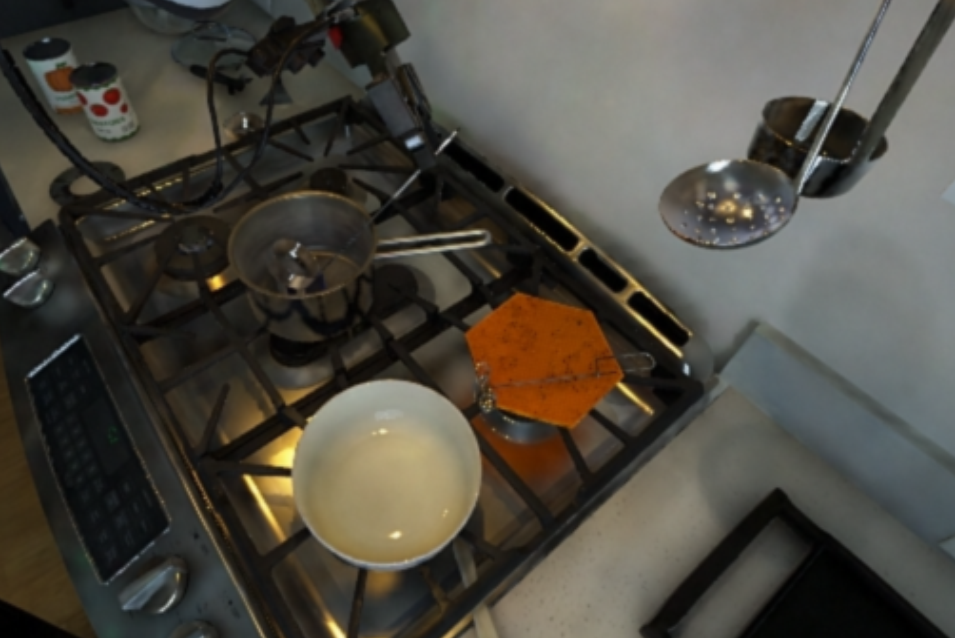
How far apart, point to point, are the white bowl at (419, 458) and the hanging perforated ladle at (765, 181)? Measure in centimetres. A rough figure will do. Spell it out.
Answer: forty-two centimetres
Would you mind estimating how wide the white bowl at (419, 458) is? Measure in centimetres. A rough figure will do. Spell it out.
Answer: eighteen centimetres
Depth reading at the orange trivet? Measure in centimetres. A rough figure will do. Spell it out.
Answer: sixty-nine centimetres
